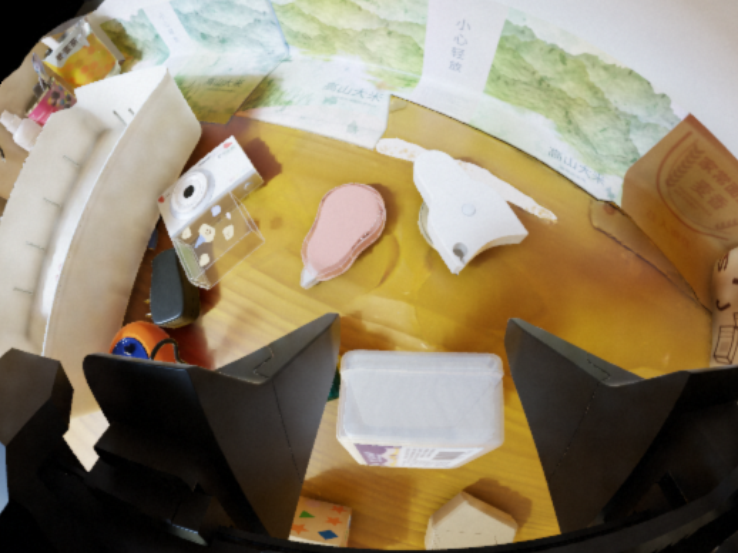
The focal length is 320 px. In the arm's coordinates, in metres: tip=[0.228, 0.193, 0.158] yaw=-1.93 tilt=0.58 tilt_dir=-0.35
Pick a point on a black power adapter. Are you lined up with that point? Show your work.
Black power adapter: pixel (173, 290)
Going straight down, the gripper lands at: (409, 342)
Gap right in the image ≈ -0.179 m
Gap up in the image ≈ 0.031 m
Image right, in the arm's axes = (cos(yaw), sin(yaw)) = (cos(-1.93), sin(-1.93)) = (-0.352, -0.936)
Image up, in the arm's axes = (-sin(yaw), cos(yaw)) = (0.936, -0.352)
Move = gap right * image right + gap up * image up = -0.179 * (-0.352, -0.936) + 0.031 * (0.936, -0.352) = (0.092, 0.157) m
New position = tip + move = (0.228, 0.193) + (0.092, 0.157) = (0.320, 0.350) m
Length of the move = sqrt(0.092^2 + 0.157^2) = 0.182 m
Lined up (within 0.02 m)? 0.182 >= 0.02, so no
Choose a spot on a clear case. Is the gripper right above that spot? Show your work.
Clear case: pixel (210, 233)
Going straight down, the gripper lands at: (409, 342)
Gap right in the image ≈ -0.147 m
Gap up in the image ≈ 0.073 m
Image right, in the arm's axes = (cos(yaw), sin(yaw)) = (cos(-1.93), sin(-1.93)) = (-0.352, -0.936)
Image up, in the arm's axes = (-sin(yaw), cos(yaw)) = (0.936, -0.352)
Move = gap right * image right + gap up * image up = -0.147 * (-0.352, -0.936) + 0.073 * (0.936, -0.352) = (0.120, 0.112) m
New position = tip + move = (0.228, 0.193) + (0.120, 0.112) = (0.348, 0.305) m
Length of the move = sqrt(0.120^2 + 0.112^2) = 0.164 m
Lined up (within 0.02 m)? 0.164 >= 0.02, so no
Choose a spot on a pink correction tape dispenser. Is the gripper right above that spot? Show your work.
Pink correction tape dispenser: pixel (331, 231)
Going straight down, the gripper lands at: (409, 342)
Gap right in the image ≈ -0.056 m
Gap up in the image ≈ 0.074 m
Image right, in the arm's axes = (cos(yaw), sin(yaw)) = (cos(-1.93), sin(-1.93)) = (-0.352, -0.936)
Image up, in the arm's axes = (-sin(yaw), cos(yaw)) = (0.936, -0.352)
Move = gap right * image right + gap up * image up = -0.056 * (-0.352, -0.936) + 0.074 * (0.936, -0.352) = (0.089, 0.026) m
New position = tip + move = (0.228, 0.193) + (0.089, 0.026) = (0.317, 0.219) m
Length of the move = sqrt(0.089^2 + 0.026^2) = 0.093 m
Lined up (within 0.02 m)? 0.093 >= 0.02, so no
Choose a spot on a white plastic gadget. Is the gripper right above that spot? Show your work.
White plastic gadget: pixel (453, 217)
Going straight down, the gripper lands at: (409, 342)
Gap right in the image ≈ 0.026 m
Gap up in the image ≈ 0.077 m
Image right, in the arm's axes = (cos(yaw), sin(yaw)) = (cos(-1.93), sin(-1.93)) = (-0.352, -0.936)
Image up, in the arm's axes = (-sin(yaw), cos(yaw)) = (0.936, -0.352)
Move = gap right * image right + gap up * image up = 0.026 * (-0.352, -0.936) + 0.077 * (0.936, -0.352) = (0.063, -0.051) m
New position = tip + move = (0.228, 0.193) + (0.063, -0.051) = (0.291, 0.142) m
Length of the move = sqrt(0.063^2 + (-0.051)^2) = 0.081 m
Lined up (within 0.02 m)? 0.081 >= 0.02, so no
